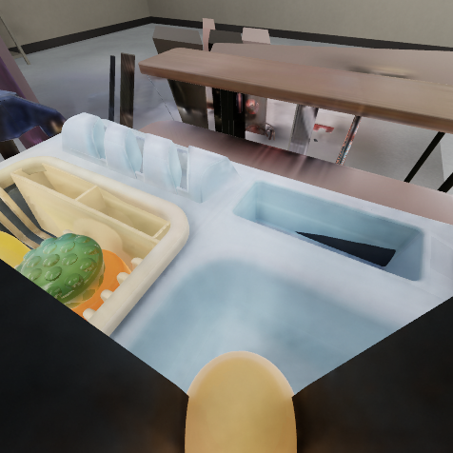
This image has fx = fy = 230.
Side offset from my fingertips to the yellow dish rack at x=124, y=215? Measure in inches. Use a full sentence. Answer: The left-right offset of the yellow dish rack at x=124, y=215 with respect to the end effector is 2.7 in left.
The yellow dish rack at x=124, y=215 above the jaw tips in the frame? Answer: Yes.
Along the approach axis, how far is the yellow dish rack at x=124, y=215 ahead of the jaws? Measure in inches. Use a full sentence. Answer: The approach-axis offset between the TCP and the yellow dish rack at x=124, y=215 is 3.1 in.
